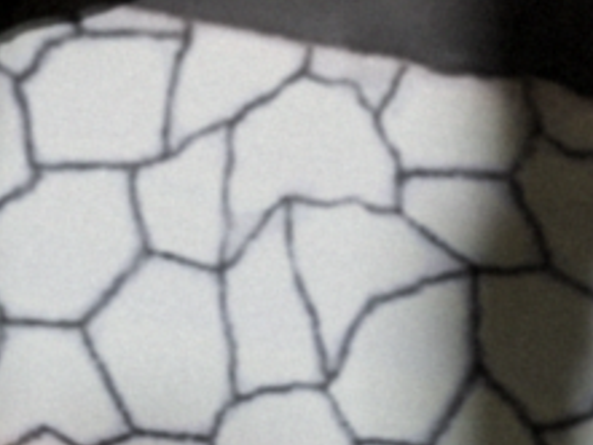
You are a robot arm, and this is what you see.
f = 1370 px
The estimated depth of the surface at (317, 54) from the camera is 28.2 cm.
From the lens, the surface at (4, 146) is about 27.7 cm away.
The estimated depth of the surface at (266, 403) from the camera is 28.4 cm.
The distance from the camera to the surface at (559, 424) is 29.0 cm.
